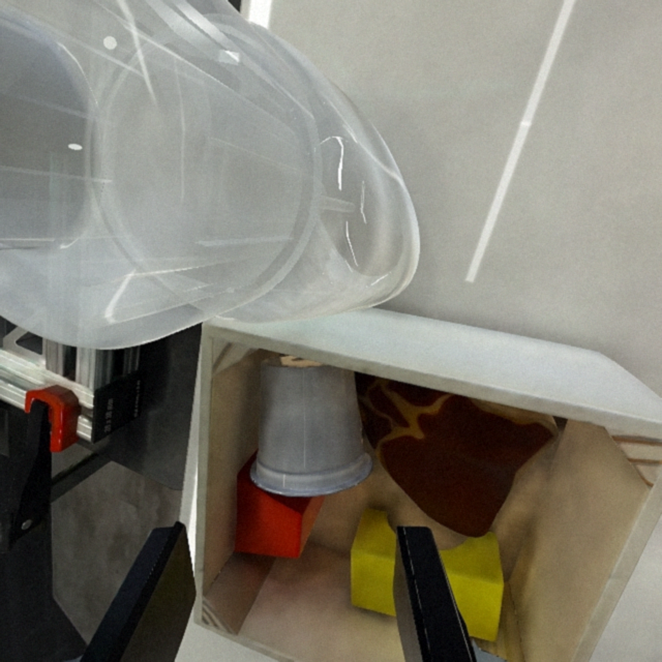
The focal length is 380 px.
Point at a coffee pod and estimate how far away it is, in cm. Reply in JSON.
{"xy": [306, 438], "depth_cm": 13.6}
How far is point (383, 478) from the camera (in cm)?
18.0
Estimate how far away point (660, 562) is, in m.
0.16
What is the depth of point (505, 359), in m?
0.12
